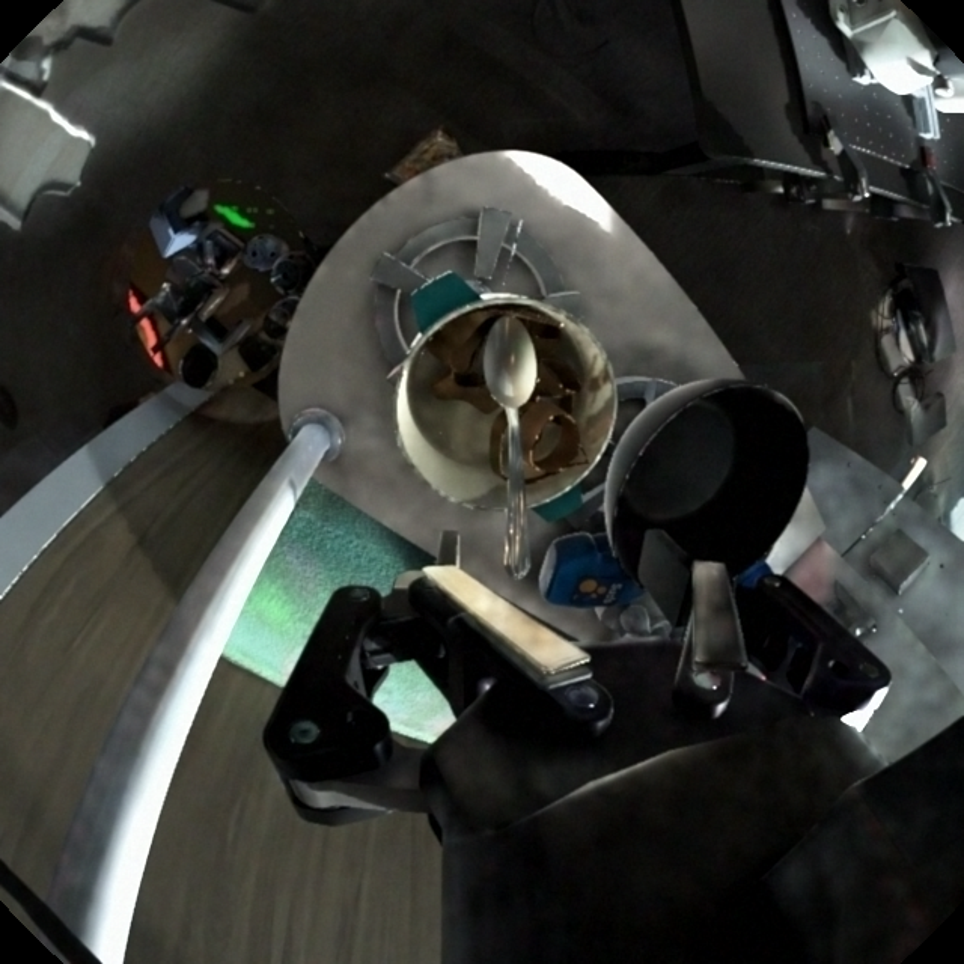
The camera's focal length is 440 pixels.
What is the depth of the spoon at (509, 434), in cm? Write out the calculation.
Actual size ≈ 14.5 cm
Endpoints: (509, 316), (509, 575)
Size in pixels = 575 − 316 = 259 px
Depth = focal length × actual size / size in pixels = 440 × 14.5 / 259 = 24.6 cm
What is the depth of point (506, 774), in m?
0.06
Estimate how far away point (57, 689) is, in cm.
33.5
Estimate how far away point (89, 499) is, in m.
0.55
